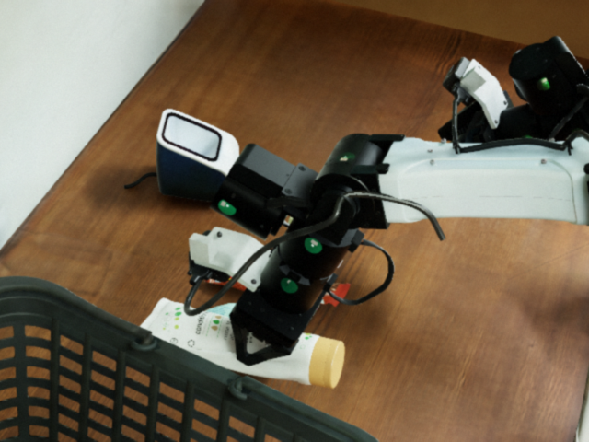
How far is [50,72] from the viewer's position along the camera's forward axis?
1.771 meters

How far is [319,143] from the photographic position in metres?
2.007

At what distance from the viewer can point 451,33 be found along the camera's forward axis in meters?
2.295

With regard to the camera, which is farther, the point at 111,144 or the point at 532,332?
the point at 111,144

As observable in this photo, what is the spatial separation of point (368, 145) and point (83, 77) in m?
0.748

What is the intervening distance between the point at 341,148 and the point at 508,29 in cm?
111.8

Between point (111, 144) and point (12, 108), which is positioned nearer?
point (12, 108)

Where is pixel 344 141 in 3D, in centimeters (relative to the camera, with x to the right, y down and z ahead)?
(4.4, -6.9, 124.4)

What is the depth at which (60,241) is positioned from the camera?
1780 mm

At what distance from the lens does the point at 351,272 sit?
70.06 inches

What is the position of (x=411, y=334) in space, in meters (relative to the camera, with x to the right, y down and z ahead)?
(0.139, 0.135, 1.693)

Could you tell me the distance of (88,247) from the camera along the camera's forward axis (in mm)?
1776

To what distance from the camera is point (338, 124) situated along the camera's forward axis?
6.724 ft

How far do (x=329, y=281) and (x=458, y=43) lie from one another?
1048 mm

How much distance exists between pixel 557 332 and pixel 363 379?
26.1 cm

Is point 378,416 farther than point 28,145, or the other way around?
point 28,145

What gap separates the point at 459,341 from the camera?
1.691 m
